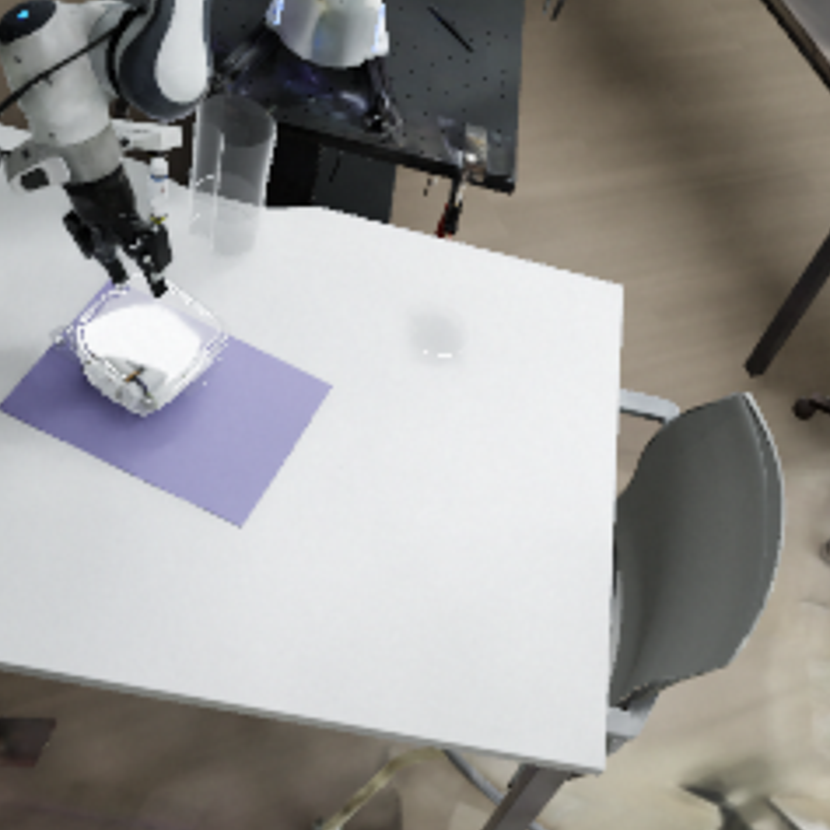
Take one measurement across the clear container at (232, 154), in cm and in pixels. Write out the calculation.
True size ≈ 21.9 cm
Opposite edges: (222, 258), (239, 94)
Apparent size = √((239 − 222)² + (258 − 94)²) = 165 px
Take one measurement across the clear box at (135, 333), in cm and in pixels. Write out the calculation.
True size ≈ 16.6 cm
Opposite edges: (98, 296), (195, 393)
Apparent size = √((195 − 98)² + (393 − 296)²) = 137 px
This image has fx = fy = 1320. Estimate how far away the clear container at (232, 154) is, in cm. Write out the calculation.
Distance = focal length × true size / apparent size = 1320 × 21.9 / 165 = 175.2 cm
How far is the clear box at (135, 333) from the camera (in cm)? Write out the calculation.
Distance = focal length × true size / apparent size = 1320 × 16.6 / 137 = 159.9 cm
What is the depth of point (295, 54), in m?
2.038
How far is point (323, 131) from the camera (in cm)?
196.6
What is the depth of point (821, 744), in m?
2.598
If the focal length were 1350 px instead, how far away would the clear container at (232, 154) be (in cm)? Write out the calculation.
Distance = focal length × true size / apparent size = 1350 × 21.9 / 165 = 179.2 cm
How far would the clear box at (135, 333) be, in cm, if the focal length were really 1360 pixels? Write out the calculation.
Distance = focal length × true size / apparent size = 1360 × 16.6 / 137 = 164.8 cm
